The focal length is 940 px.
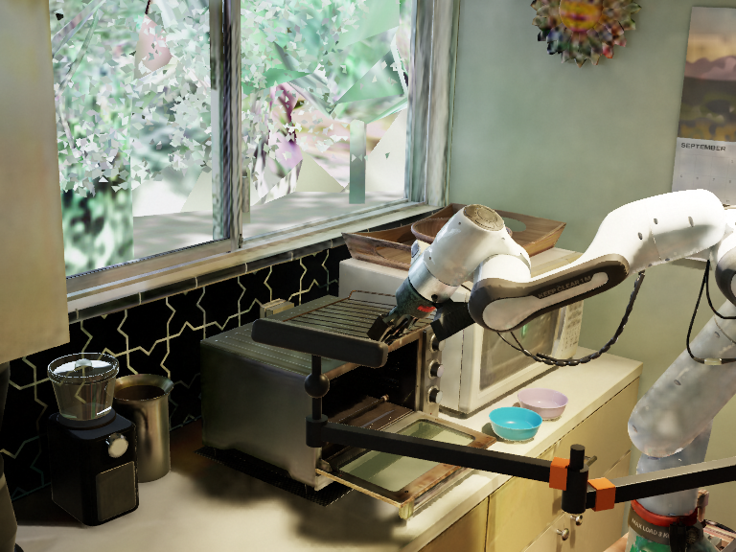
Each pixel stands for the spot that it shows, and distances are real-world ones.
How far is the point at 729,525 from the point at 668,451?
1.078 meters

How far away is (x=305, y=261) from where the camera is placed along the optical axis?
7.577 feet

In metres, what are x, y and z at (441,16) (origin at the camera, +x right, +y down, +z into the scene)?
(0.209, -0.738, 2.675)

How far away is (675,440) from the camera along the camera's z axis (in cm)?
156.5

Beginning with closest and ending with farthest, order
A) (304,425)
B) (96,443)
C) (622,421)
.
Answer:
(96,443), (304,425), (622,421)

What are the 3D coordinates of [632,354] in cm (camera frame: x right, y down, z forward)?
(71.8, 21.2, 254.6)

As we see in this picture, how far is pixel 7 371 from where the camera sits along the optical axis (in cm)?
140.8

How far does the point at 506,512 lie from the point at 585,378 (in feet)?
1.839

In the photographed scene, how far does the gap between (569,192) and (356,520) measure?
1.219 m

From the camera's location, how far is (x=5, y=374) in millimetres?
1401

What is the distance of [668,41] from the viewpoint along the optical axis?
91.08 inches

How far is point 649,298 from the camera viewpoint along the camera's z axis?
2.485m

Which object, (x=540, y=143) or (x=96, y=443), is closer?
(x=96, y=443)

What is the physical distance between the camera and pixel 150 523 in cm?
168.4

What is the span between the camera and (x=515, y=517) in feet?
6.638

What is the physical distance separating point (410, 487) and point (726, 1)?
138.2cm

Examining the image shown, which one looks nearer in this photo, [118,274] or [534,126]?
[118,274]
